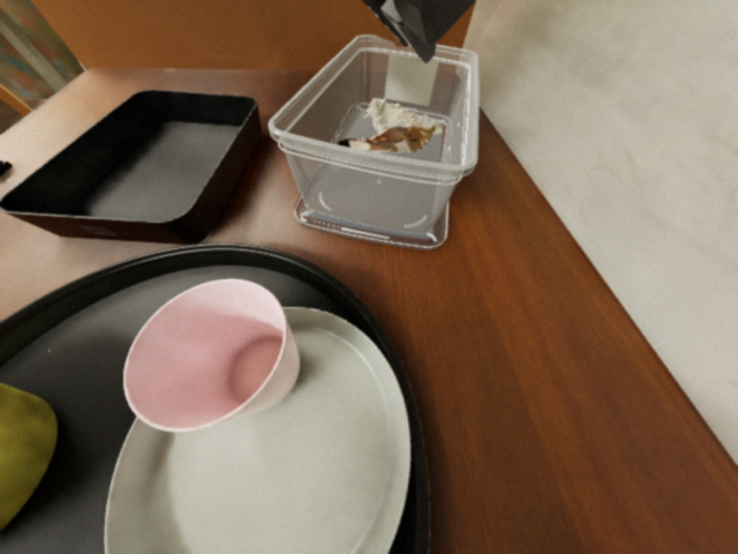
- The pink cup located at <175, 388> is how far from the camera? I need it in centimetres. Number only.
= 13.1
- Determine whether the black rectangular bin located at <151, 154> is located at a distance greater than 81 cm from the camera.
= No.
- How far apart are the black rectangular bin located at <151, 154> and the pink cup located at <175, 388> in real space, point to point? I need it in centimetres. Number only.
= 38.3
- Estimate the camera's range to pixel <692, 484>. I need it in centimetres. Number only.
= 17.1
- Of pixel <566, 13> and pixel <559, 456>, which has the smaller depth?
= pixel <559, 456>
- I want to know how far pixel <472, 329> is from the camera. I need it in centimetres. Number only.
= 22.5
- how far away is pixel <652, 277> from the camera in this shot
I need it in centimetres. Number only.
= 22.1
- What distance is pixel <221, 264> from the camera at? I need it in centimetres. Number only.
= 24.4
